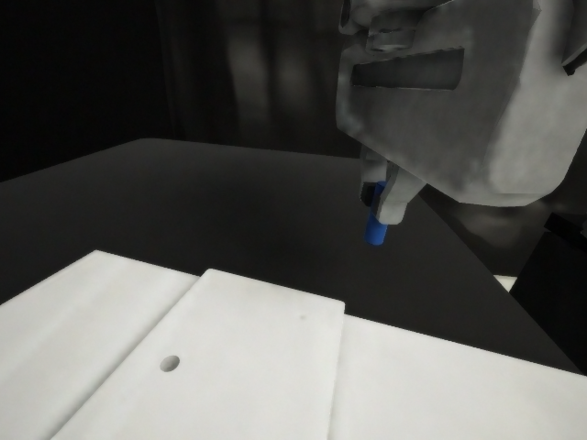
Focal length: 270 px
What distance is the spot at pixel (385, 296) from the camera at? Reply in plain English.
The range from the camera to the spot at pixel (385, 296) is 22.4 centimetres.
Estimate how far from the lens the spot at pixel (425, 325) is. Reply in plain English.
From the lens, the spot at pixel (425, 325) is about 19.9 centimetres away.
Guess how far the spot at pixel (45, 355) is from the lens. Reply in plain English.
The distance from the camera to the spot at pixel (45, 355) is 15.1 centimetres.
